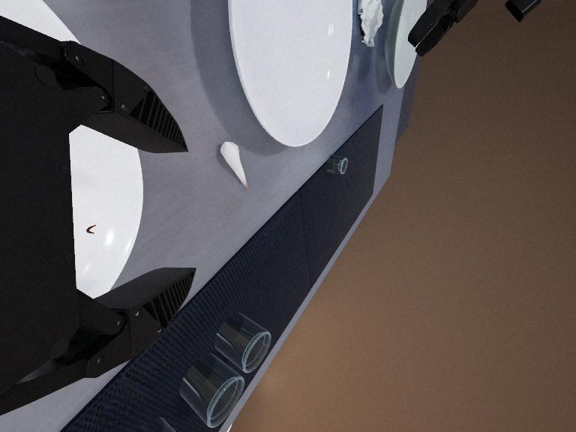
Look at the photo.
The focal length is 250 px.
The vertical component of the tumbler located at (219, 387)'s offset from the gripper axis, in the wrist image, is 30 cm down.
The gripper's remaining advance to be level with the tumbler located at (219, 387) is 21 cm.
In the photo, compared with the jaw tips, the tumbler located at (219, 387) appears lower.
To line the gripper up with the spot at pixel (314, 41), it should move 9 cm to the right and 30 cm up.
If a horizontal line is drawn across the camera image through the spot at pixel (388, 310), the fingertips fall above it.
